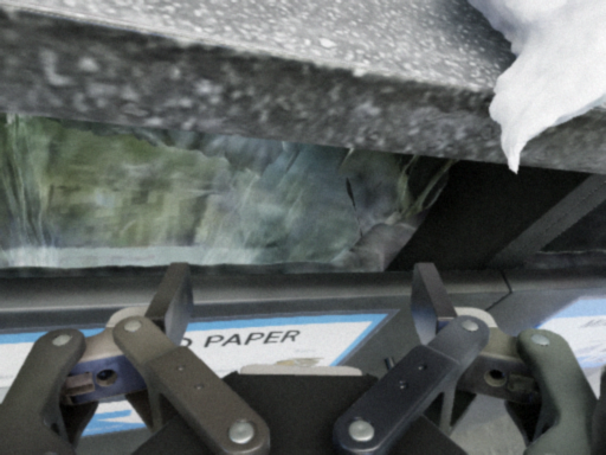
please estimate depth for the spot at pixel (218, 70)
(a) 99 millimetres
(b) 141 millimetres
b
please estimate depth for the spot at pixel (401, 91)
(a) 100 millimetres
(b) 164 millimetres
b
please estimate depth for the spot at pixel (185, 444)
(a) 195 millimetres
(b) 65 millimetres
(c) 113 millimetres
c
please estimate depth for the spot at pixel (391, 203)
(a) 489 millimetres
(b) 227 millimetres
a
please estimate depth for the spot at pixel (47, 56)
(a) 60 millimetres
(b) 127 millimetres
b
